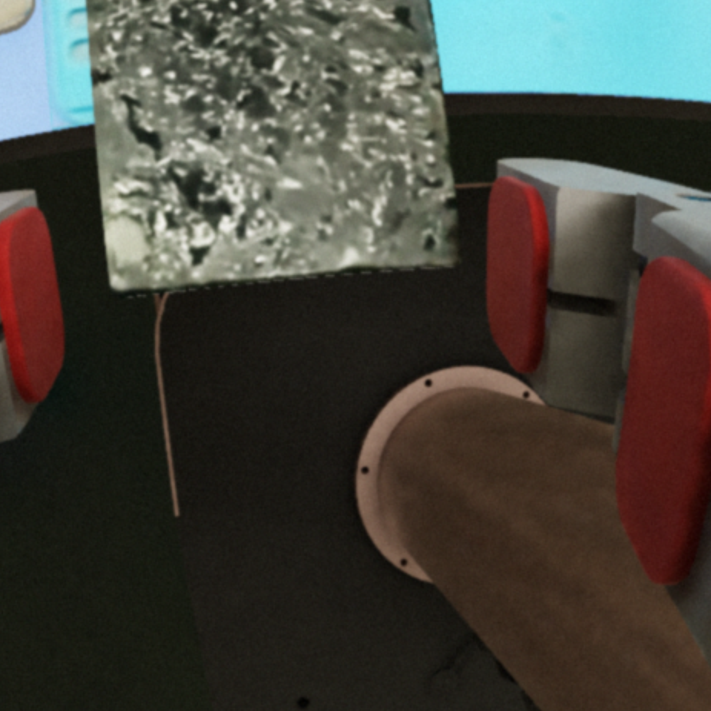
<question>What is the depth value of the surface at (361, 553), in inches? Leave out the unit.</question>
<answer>25.4</answer>
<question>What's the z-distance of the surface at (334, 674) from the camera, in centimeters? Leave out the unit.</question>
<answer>64.6</answer>
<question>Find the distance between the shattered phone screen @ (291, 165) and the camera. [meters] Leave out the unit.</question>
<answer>0.146</answer>
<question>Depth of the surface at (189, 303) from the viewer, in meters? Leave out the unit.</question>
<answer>0.606</answer>
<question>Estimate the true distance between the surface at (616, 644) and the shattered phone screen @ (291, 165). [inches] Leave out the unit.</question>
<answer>8.1</answer>
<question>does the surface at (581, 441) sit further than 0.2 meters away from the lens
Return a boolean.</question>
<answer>True</answer>
